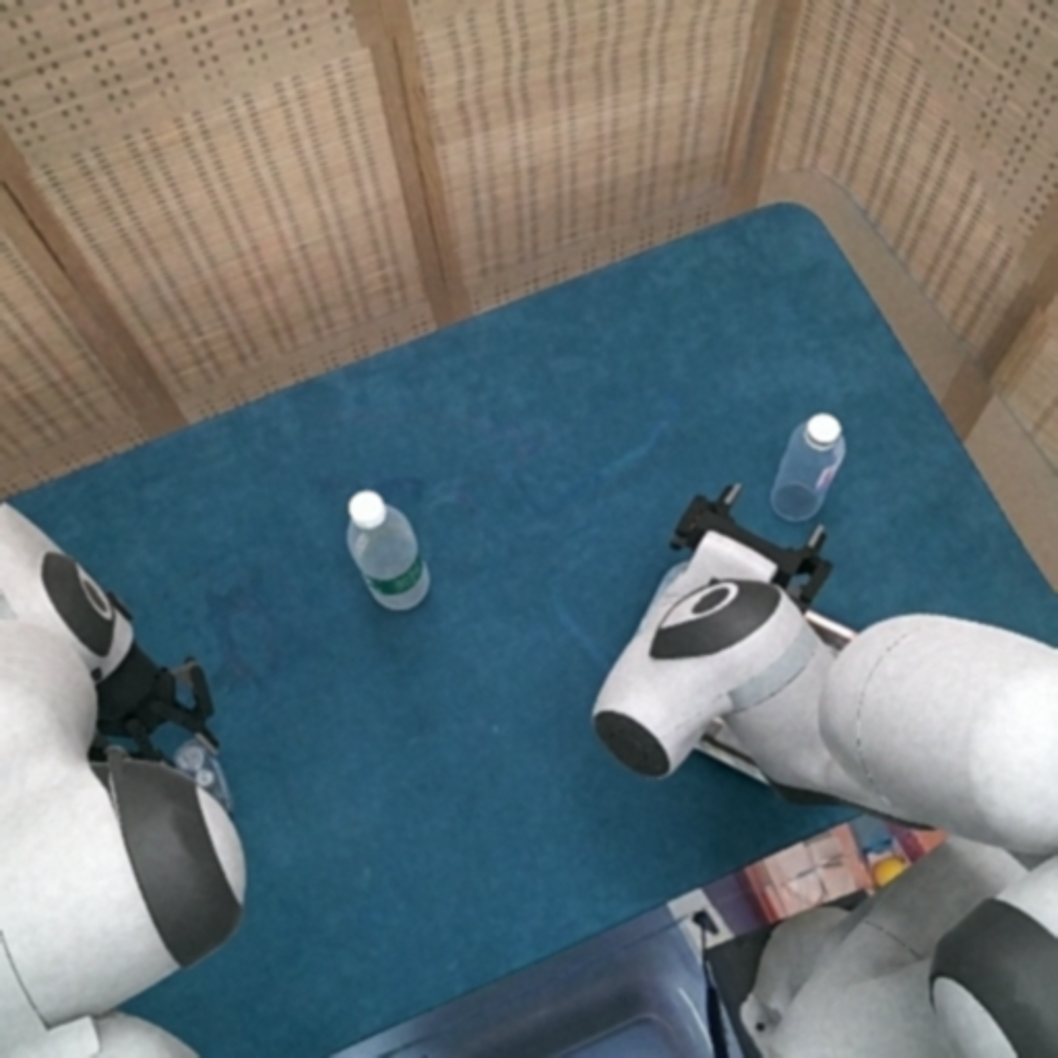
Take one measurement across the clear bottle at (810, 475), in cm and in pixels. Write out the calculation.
Physical size ≈ 5.3 cm
Edge pixels: (781, 462), (828, 483)
Size in pixels = √((828 − 781)² + (483 − 462)²) = 51 px
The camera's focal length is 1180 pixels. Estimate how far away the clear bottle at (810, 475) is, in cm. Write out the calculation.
Depth = focal length × physical size / size in pixels = 1180 × 5.3 / 51 = 122.6 cm
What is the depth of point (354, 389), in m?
1.402
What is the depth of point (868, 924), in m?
0.822
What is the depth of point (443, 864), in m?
1.197
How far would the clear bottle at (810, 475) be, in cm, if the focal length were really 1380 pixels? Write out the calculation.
Depth = focal length × physical size / size in pixels = 1380 × 5.3 / 51 = 143.4 cm
